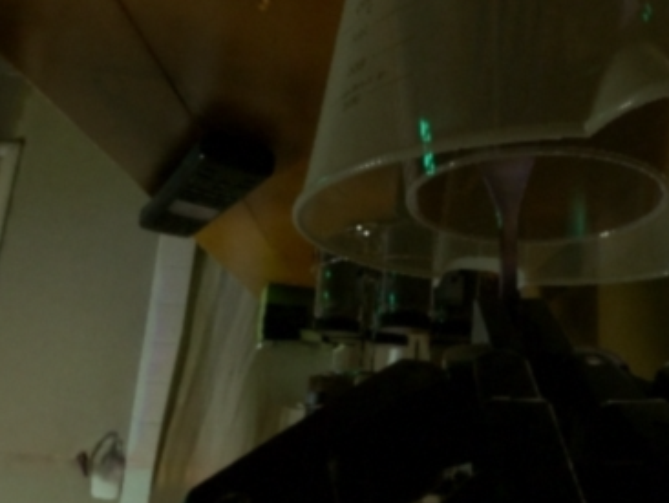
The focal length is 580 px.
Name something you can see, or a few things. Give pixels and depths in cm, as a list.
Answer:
- black remote control (240,167): 39.3 cm

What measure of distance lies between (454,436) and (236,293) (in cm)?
148.9

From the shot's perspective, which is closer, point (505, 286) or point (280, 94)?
point (505, 286)

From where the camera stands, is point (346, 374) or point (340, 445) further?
point (346, 374)

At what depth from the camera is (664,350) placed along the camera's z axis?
0.350m

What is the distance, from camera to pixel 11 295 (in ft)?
5.893

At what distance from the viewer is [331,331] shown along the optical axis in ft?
1.719

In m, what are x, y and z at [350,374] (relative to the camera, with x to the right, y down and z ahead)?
(0.014, 0.103, 0.477)

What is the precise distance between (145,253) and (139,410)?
1.510 ft

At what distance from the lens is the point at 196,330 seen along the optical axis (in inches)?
61.03

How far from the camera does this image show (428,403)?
4.36 inches

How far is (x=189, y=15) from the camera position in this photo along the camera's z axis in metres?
0.285

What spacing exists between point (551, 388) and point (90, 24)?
277 millimetres

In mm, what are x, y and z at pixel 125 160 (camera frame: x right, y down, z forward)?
(-153, -66, 459)

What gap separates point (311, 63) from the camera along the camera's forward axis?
30.8 centimetres

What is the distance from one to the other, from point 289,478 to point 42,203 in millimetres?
1983

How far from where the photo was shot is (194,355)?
1535 mm

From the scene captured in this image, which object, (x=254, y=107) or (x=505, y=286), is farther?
(x=254, y=107)
